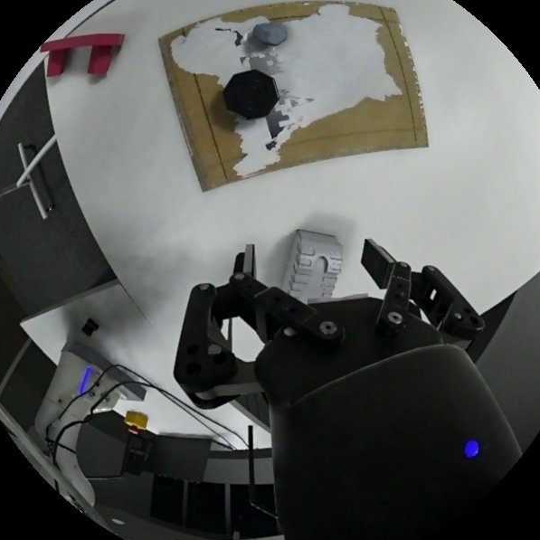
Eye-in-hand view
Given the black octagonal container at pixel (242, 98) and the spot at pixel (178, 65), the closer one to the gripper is the black octagonal container.
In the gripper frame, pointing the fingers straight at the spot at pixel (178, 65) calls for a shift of 12.4 centimeters to the left and 18.1 centimeters up.
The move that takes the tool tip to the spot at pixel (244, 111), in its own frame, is 5.1 centimeters to the left, 11.1 centimeters up and 6.4 centimeters forward.
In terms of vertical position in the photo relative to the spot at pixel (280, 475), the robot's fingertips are further up.
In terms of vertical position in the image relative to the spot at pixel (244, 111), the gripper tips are further down.
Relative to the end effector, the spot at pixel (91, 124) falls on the left.
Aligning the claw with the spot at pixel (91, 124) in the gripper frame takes 25.2 centimeters to the left and 14.0 centimeters up.
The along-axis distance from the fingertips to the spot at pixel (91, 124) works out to 9.4 centimeters.
